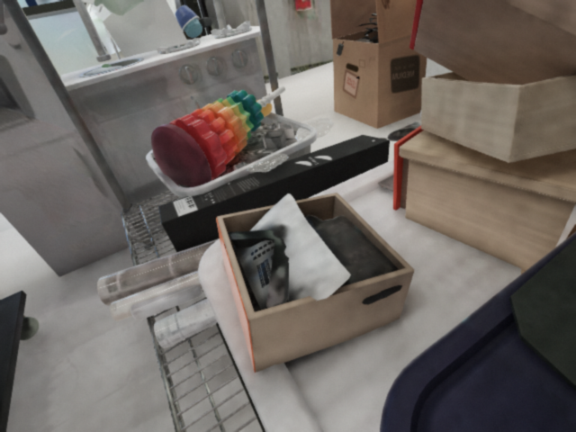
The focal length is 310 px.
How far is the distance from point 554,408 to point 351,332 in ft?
0.441

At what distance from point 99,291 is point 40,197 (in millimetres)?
412

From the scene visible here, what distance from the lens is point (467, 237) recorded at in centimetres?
31.9

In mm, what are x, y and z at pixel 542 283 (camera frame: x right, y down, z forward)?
(147, 39, 178)

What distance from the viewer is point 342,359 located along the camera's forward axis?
0.814 feet

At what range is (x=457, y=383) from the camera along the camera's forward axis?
0.501 ft

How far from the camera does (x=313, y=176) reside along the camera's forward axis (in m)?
0.615

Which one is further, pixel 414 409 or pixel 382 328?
pixel 382 328

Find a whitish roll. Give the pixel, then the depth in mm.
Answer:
(181,323), 446 mm

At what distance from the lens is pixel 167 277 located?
54.3 cm

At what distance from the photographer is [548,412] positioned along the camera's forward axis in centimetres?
13.6

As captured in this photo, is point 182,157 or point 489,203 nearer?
point 489,203

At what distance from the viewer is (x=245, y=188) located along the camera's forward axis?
58.2 centimetres

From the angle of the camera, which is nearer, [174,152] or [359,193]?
[359,193]

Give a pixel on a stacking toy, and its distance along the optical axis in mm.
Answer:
[185,155], 575 mm

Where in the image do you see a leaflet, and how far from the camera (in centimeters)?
[316, 279], 22.3 centimeters

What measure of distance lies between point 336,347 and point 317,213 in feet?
0.454

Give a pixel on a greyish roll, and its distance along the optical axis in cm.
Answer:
(184, 292), 51.4 cm

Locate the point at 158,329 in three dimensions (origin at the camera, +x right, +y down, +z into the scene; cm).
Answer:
(-18.4, 16.2, 44.1)

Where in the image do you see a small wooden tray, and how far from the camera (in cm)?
(274, 325), 21.3 cm

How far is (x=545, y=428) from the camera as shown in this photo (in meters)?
0.132

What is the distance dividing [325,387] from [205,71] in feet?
2.747
